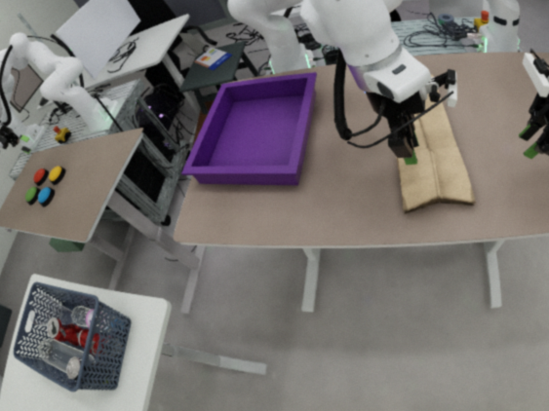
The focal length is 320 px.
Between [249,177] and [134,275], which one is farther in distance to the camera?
[134,275]

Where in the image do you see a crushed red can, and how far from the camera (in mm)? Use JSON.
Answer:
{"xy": [73, 330], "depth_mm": 661}

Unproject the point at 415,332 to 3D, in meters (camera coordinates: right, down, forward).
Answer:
(0.614, 0.554, 1.226)

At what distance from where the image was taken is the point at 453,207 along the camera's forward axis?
0.59 m

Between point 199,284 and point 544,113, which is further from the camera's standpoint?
point 199,284

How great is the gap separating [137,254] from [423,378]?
1.74 m

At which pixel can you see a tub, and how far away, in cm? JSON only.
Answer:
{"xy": [273, 135], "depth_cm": 84.2}

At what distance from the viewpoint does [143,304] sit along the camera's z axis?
69.7cm

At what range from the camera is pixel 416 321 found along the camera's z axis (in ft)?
4.09

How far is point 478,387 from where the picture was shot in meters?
1.01

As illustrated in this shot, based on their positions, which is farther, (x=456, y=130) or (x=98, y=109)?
(x=98, y=109)

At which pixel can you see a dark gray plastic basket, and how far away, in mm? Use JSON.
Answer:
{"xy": [72, 299], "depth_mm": 689}

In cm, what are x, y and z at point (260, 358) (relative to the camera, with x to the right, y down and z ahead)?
(-5.3, 71.3, 137.2)

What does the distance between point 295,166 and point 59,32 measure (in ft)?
5.74

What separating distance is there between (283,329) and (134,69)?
1.66m

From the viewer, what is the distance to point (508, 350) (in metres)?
1.03

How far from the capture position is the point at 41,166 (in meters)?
1.25

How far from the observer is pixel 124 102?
4.984 feet

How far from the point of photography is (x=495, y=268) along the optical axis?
1.19m

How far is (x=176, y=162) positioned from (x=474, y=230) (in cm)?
182.5
